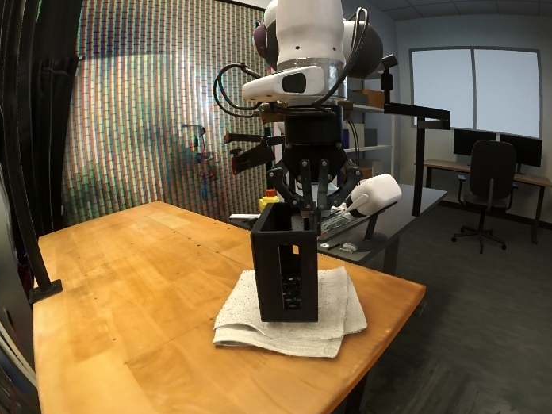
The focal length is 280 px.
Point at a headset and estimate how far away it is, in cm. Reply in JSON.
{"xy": [376, 189], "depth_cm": 72.3}
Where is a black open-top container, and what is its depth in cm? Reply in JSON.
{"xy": [274, 222], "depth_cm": 44.3}
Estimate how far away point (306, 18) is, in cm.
26.0
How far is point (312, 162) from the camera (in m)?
0.351
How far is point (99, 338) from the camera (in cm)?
34.9
